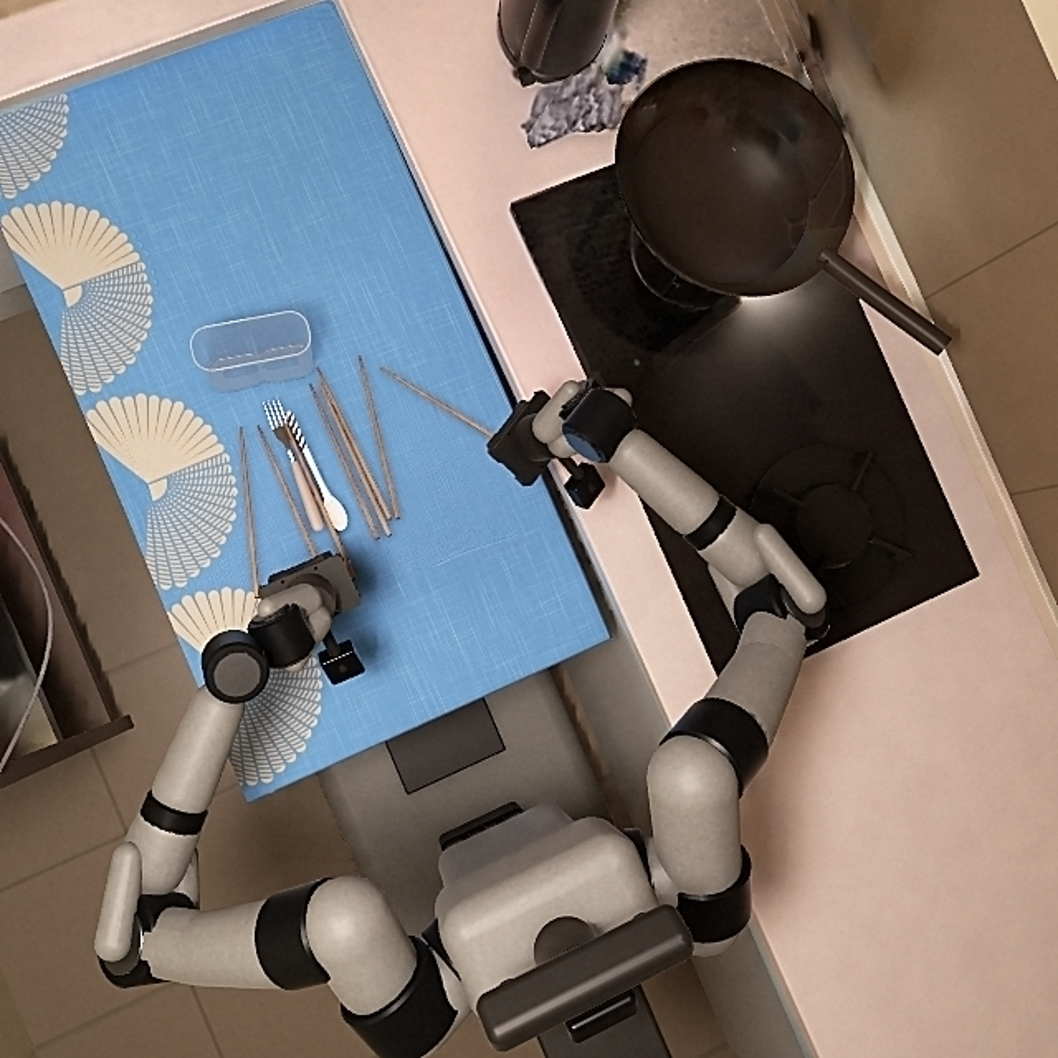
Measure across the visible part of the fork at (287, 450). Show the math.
Actual size ≈ 18.3 cm
Edges: (269, 405), (320, 530)
Size in pixels = √((320 − 269)² + (530 − 405)²) = 135 px
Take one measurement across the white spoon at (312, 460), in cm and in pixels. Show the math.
Actual size ≈ 17.4 cm
Edges: (290, 411), (343, 528)
Size in pixels = √((343 − 290)² + (528 − 411)²) = 128 px
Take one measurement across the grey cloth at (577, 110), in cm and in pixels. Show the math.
Actual size ≈ 8.1 cm
Edges: (554, 95), (603, 128)
Size in pixels = √((603 − 554)² + (128 − 95)²) = 59 px
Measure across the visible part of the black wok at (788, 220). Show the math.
Actual size ≈ 25.5 cm
Edges: (682, 278), (854, 185)
Size in pixels = √((854 − 682)² + (278 − 185)²) = 196 px
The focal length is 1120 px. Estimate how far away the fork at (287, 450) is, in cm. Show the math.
Distance from the camera = focal length × actual size ÷ size in pixels = 1120 × 18.3 ÷ 135 = 151.8 cm
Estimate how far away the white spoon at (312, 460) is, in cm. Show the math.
Distance from the camera = focal length × actual size ÷ size in pixels = 1120 × 17.4 ÷ 128 = 152.2 cm
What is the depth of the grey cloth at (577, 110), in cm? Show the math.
Distance from the camera = focal length × actual size ÷ size in pixels = 1120 × 8.1 ÷ 59 = 153.8 cm
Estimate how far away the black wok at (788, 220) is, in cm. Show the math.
Distance from the camera = focal length × actual size ÷ size in pixels = 1120 × 25.5 ÷ 196 = 145.7 cm
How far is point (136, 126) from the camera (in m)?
1.518
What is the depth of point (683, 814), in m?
0.995
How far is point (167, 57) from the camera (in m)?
1.532
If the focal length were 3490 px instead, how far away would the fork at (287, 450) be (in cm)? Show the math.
Distance from the camera = focal length × actual size ÷ size in pixels = 3490 × 18.3 ÷ 135 = 473.1 cm
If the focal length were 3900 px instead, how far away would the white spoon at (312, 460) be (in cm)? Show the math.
Distance from the camera = focal length × actual size ÷ size in pixels = 3900 × 17.4 ÷ 128 = 530.2 cm
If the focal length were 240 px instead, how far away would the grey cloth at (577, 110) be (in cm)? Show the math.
Distance from the camera = focal length × actual size ÷ size in pixels = 240 × 8.1 ÷ 59 = 32.9 cm
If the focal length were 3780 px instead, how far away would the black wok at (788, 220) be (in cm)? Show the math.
Distance from the camera = focal length × actual size ÷ size in pixels = 3780 × 25.5 ÷ 196 = 491.8 cm
